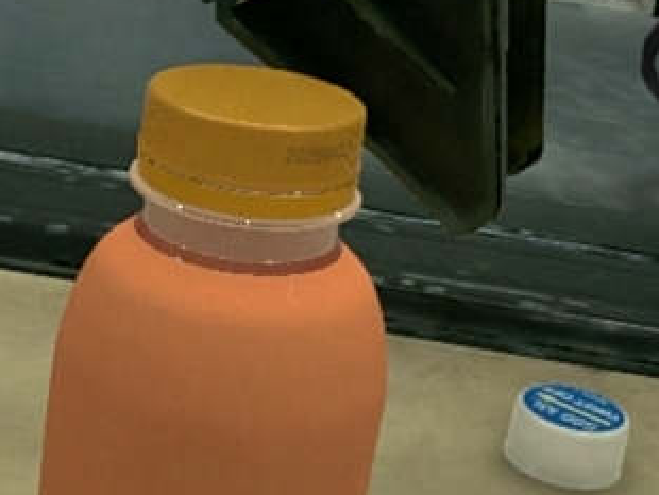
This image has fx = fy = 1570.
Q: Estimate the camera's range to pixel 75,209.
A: 536 millimetres
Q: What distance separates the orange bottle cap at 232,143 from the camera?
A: 262 millimetres
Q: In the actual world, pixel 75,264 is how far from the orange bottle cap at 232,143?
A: 278 millimetres
